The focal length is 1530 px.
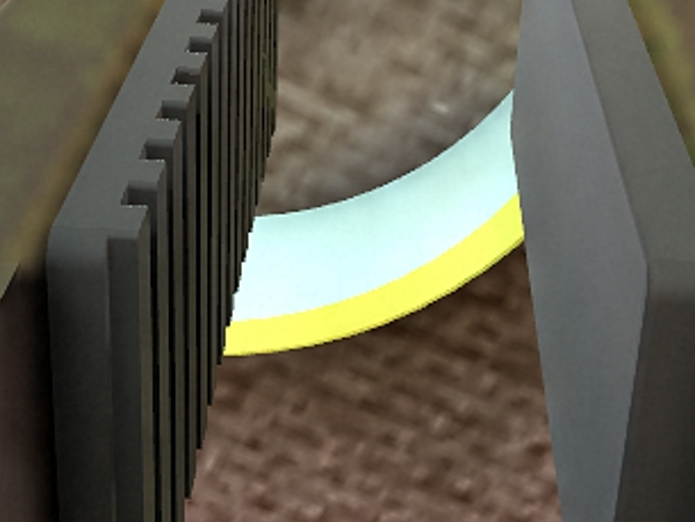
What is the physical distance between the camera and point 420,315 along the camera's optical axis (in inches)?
6.77

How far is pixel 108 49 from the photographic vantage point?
0.068 m

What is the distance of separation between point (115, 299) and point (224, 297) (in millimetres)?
30

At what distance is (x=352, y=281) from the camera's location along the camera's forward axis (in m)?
0.147

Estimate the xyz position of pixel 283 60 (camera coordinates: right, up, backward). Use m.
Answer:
(-0.007, 0.021, -0.159)

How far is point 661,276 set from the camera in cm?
5.3

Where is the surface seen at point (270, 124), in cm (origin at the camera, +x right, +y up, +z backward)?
(-0.6, 1.0, -11.1)

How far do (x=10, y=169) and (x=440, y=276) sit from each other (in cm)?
8.9

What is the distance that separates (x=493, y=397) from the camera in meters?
0.176

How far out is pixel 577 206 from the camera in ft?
0.241

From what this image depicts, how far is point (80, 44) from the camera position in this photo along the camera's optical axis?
2.68 inches

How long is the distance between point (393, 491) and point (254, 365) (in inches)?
0.92

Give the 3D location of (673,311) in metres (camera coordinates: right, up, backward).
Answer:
(0.011, -0.002, -0.053)

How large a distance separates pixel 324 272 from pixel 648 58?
0.081 m

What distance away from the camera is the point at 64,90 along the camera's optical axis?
6.3 cm

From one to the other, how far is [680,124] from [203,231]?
0.075 ft

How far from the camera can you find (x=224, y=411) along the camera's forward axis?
178 mm
